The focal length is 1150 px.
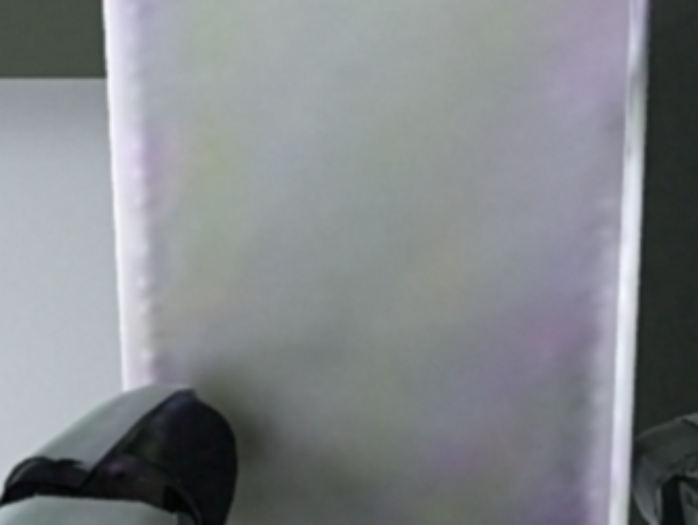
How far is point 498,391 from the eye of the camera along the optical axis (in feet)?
0.62

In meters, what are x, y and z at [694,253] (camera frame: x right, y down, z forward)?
(0.077, -0.002, 0.255)

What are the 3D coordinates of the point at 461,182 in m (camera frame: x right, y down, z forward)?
(0.018, -0.013, 0.186)

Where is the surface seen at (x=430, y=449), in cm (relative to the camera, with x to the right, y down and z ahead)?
(1.4, 3.1, 19.2)

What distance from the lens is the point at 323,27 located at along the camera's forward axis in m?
0.19

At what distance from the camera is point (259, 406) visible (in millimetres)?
198

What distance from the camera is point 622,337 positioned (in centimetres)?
18.1

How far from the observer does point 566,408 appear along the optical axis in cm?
18.5

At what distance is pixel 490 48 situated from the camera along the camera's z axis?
0.18 meters

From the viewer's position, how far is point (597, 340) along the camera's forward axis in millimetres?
183

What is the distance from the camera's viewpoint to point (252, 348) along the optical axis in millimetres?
198

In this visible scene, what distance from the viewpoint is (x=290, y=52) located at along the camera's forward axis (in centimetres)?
19.1

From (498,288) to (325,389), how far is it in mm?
34

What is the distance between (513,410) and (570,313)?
1.9 centimetres
